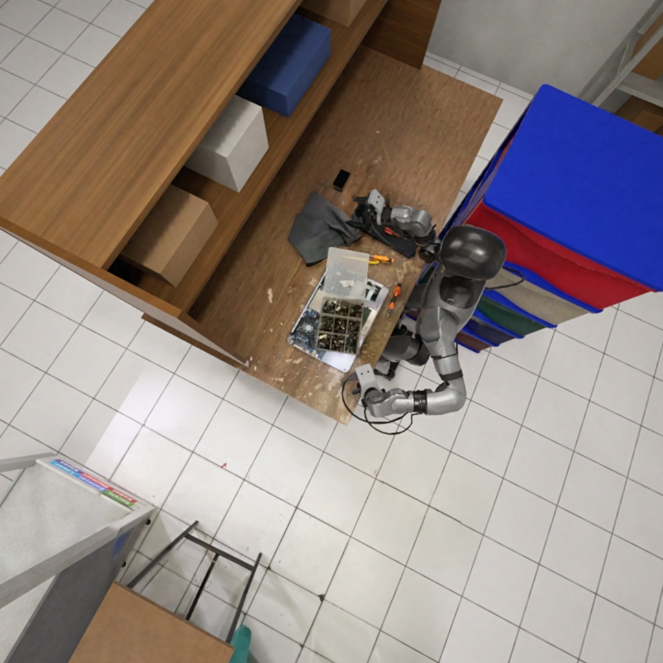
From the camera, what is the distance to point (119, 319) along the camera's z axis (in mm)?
1967

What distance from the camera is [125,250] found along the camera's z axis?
0.766 metres

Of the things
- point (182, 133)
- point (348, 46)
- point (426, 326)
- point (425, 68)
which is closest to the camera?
point (182, 133)

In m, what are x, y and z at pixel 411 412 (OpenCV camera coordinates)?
(0.213, 0.215, 0.923)

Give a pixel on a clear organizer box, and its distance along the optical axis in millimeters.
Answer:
(351,280), 1229 millimeters

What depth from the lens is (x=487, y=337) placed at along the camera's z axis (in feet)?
5.753

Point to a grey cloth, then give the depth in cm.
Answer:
(323,219), 124.1 cm

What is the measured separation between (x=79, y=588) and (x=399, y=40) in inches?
98.80

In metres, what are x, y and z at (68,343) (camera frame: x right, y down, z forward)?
(-1.461, 0.067, 1.924)

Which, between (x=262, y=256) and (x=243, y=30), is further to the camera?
(x=262, y=256)

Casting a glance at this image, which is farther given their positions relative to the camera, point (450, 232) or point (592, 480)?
point (592, 480)

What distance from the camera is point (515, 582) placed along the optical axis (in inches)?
68.61

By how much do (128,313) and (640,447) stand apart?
296.4 cm

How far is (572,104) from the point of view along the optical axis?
1035 millimetres

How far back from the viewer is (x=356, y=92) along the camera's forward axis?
1.446 metres

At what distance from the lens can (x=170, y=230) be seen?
0.782 m

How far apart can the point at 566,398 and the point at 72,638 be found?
2.663 metres

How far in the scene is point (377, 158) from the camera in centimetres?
137.7

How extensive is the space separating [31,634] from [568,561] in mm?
2292
